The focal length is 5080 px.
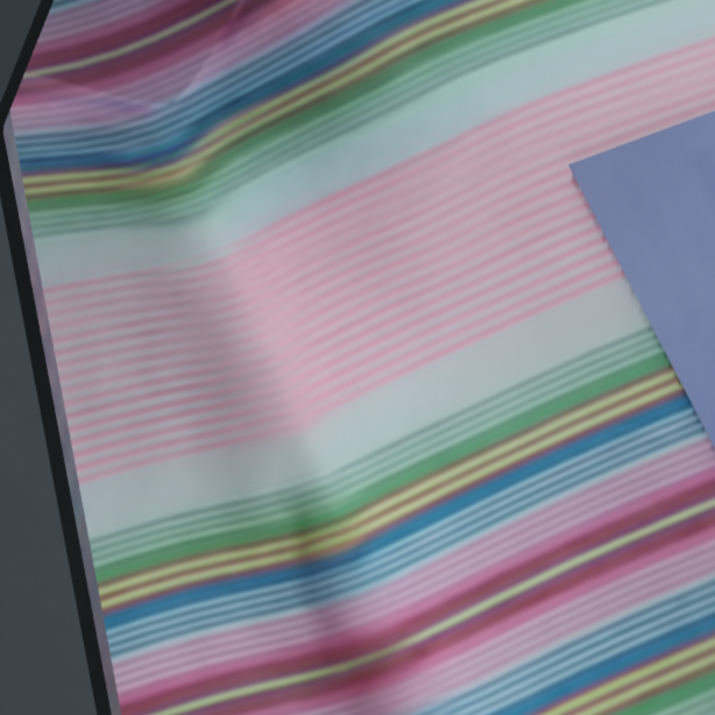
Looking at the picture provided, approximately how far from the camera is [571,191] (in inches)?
43.16

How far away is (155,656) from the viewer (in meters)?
1.030

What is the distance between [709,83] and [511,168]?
4.8 centimetres

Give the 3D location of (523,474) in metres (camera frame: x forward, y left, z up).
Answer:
(1.056, -0.035, -0.024)

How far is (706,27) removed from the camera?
1.121m

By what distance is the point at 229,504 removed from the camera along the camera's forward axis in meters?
1.059

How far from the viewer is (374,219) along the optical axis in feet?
3.623

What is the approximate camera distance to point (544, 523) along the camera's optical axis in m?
1.047

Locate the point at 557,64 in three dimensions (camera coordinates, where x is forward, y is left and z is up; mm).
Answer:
(1119, -44, 64)

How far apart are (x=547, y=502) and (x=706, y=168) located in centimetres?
8.9

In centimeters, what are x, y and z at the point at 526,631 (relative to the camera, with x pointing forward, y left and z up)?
(103.3, -3.5, -5.6)

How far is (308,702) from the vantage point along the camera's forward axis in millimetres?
1028

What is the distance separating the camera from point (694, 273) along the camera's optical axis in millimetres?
1076

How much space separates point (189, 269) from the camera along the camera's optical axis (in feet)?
3.618

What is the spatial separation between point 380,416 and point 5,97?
367 millimetres

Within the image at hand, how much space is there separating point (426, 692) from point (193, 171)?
0.494ft
